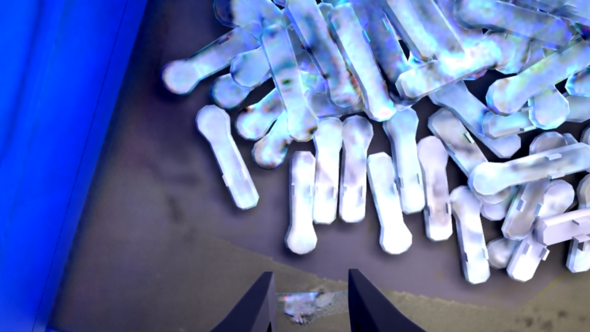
Operator: Estimate the true distance between point (7, 6) and the whitish elongated stick located at (302, 211). Answer in m.
Robot: About 0.100 meters.
Operator: What distance is point (453, 272) from the camera at? Answer in m.
Robot: About 0.144 meters.
Operator: In this picture, how far from the camera is the whitish elongated stick located at (302, 211)? Answer in m.
Robot: About 0.136 meters.
Operator: Give an estimate of the distance between point (9, 39) and point (554, 249). Answer in m.
Robot: About 0.181 meters.
Operator: Going by depth from the camera, is point (7, 6) the nearer one relative to point (554, 249)? Return a boolean.
Robot: True
Operator: Determine whether point (139, 158) is positioned at a distance of less than 0.1 meters from the camera. Return a boolean.
Robot: False
Operator: Point (9, 39) is how far from the camera? Answer in m.
Robot: About 0.072 meters.
Operator: Give the 3D distance separating point (139, 158) and point (453, 272). Answer in m.
Robot: About 0.130 meters.
